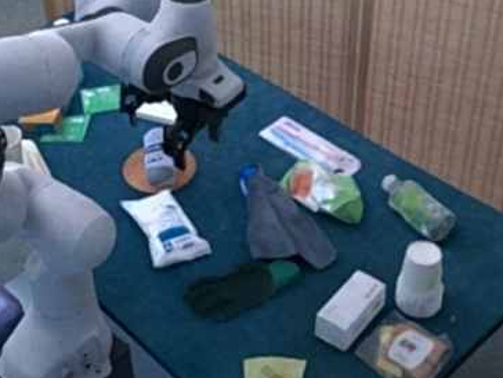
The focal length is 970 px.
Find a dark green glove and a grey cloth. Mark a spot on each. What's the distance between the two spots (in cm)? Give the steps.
Dark green glove: pixel (243, 283), depth ≈ 181.3 cm
Grey cloth: pixel (300, 234), depth ≈ 187.4 cm
Difference across the image ≈ 14.1 cm
Depth difference = 187.4 - 181.3 = 6.1 cm
Distance = √(difference across the image² + depth difference²) = √(14.1² + 6.1²) = 15.4 cm
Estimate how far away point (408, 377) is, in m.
1.64
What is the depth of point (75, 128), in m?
2.24
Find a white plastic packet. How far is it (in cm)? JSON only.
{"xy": [172, 241], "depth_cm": 189.5}
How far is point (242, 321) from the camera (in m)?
1.77
